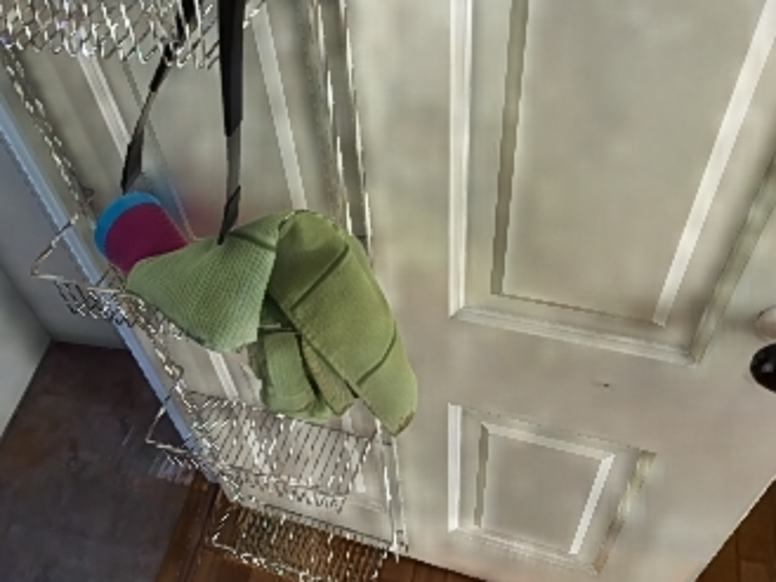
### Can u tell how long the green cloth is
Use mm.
233

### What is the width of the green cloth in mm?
145

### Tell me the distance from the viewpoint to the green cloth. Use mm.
657

